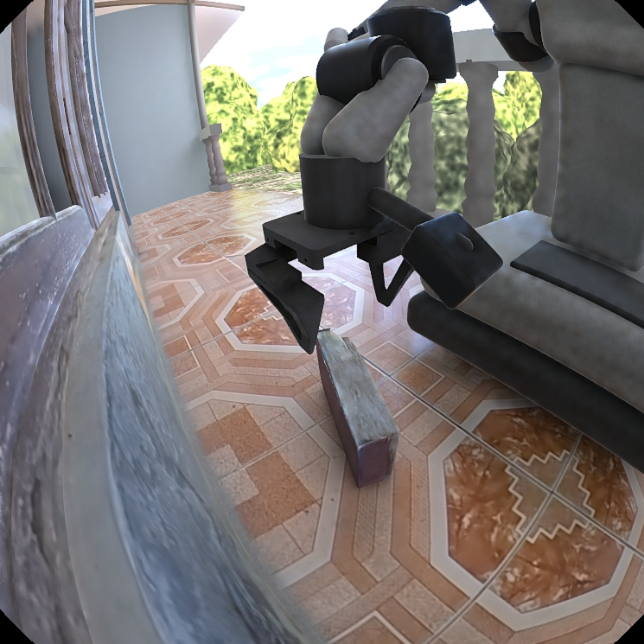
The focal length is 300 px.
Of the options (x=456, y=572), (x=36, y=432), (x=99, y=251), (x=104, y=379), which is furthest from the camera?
(x=99, y=251)

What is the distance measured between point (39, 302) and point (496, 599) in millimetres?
464

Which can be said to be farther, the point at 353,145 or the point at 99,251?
the point at 99,251

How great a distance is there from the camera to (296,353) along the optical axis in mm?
524

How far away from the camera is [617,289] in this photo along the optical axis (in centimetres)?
24.3

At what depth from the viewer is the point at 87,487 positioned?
0.09 metres

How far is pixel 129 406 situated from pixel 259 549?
0.679 feet

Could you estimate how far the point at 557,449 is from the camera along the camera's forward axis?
288 mm

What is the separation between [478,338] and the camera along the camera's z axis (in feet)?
1.19

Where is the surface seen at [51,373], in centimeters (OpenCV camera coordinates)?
(-16.7, 3.2, 12.9)

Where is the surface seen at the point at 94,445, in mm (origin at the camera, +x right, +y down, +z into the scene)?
(-116, 63, 112)

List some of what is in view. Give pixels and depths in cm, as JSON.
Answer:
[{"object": "grey block", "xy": [347, 394], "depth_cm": 30.4}]

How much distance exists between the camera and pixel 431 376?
0.44m

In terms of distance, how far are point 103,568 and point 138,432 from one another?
12.5 cm

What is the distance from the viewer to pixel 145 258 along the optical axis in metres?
1.14

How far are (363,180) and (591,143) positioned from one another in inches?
14.85

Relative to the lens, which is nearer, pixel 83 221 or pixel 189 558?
pixel 189 558

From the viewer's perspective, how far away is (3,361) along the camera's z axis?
79 mm
